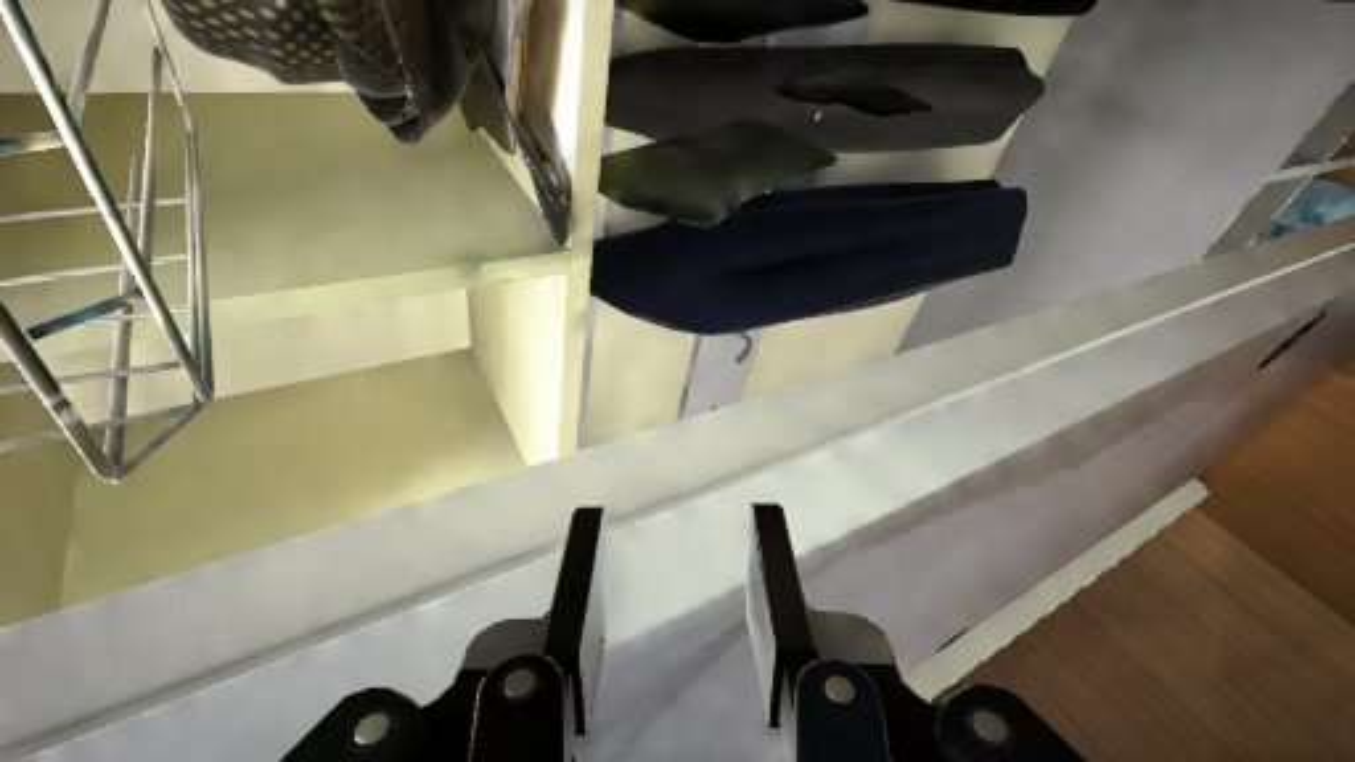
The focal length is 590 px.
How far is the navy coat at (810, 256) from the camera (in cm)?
81.1
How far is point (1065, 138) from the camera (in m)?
1.04
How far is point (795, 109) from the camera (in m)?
0.70
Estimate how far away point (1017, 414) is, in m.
0.28
